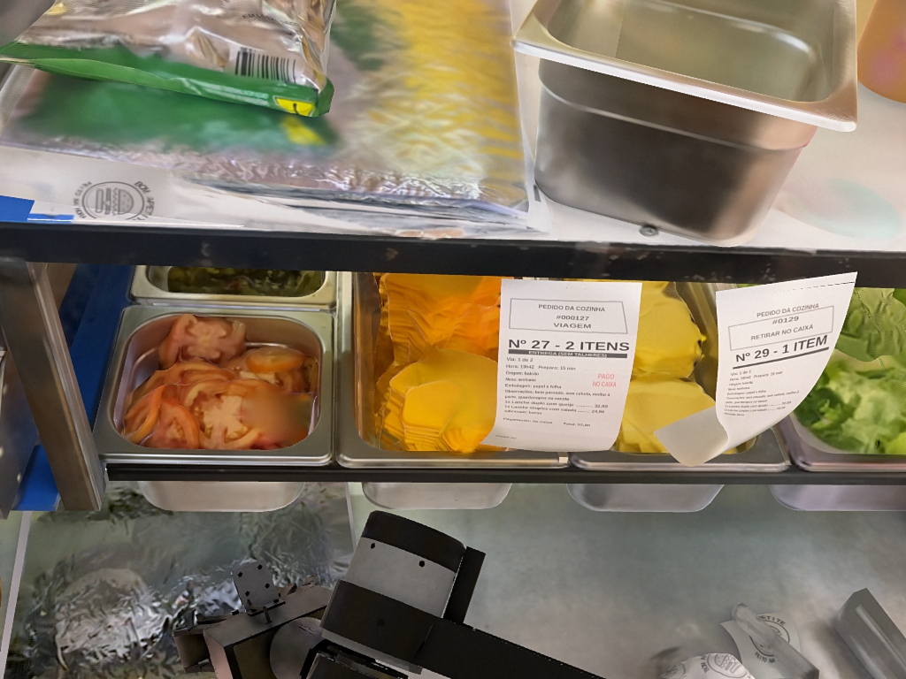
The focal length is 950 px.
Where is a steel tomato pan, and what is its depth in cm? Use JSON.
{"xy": [271, 328], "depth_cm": 85.0}
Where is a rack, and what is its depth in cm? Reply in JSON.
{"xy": [833, 238], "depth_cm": 57.5}
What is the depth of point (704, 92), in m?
0.47
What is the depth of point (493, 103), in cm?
62.9
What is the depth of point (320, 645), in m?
0.56
